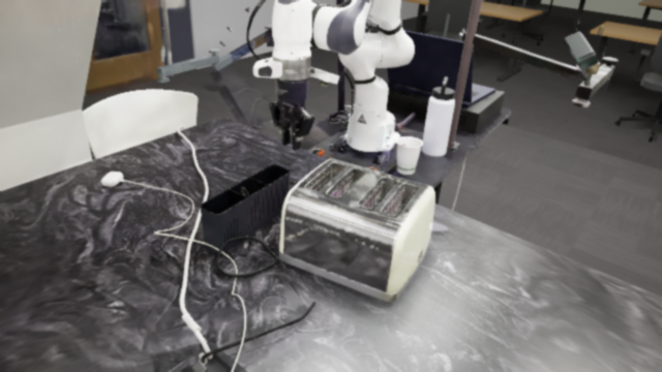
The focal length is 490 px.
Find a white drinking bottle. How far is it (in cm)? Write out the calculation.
Pixel: (438, 134)
Endpoints: (432, 155), (445, 77)
Size in the image = sqrt((445 - 432)^2 + (155 - 77)^2) = 79 px
Physical size ≈ 28.2 cm
Depth = focal length * physical size / size in the image = 490 * 28.2 / 79 = 174.9 cm
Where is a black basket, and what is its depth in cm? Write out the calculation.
Pixel: (268, 189)
Endpoints: (233, 186), (258, 228)
Size in the image = sqrt((258 - 233)^2 + (228 - 186)^2) = 49 px
Physical size ≈ 12.0 cm
Depth = focal length * physical size / size in the image = 490 * 12.0 / 49 = 120.0 cm
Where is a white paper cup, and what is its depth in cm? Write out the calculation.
Pixel: (409, 159)
Endpoints: (409, 136), (409, 174)
Size in the image = 174 - 136 = 38 px
Physical size ≈ 13.2 cm
Depth = focal length * physical size / size in the image = 490 * 13.2 / 38 = 170.2 cm
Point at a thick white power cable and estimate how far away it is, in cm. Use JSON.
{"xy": [190, 321], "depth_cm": 85.1}
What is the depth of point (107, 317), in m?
0.906
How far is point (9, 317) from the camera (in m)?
0.892
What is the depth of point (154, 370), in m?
0.811
